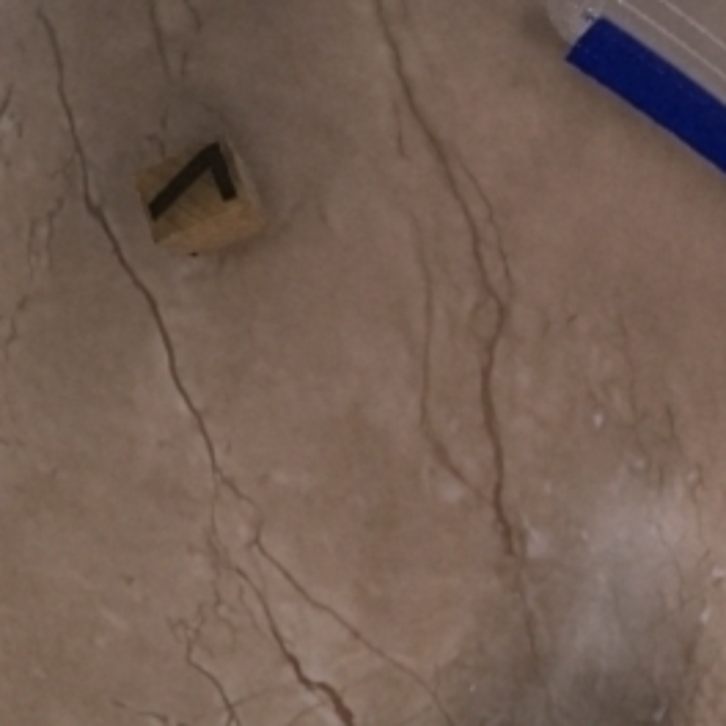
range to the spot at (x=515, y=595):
0.23 meters
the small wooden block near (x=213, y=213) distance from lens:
0.17 meters
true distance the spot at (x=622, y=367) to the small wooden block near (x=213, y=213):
0.14 meters
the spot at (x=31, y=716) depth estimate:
0.23 meters
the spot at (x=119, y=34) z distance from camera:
0.21 meters
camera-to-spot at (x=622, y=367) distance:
0.22 meters
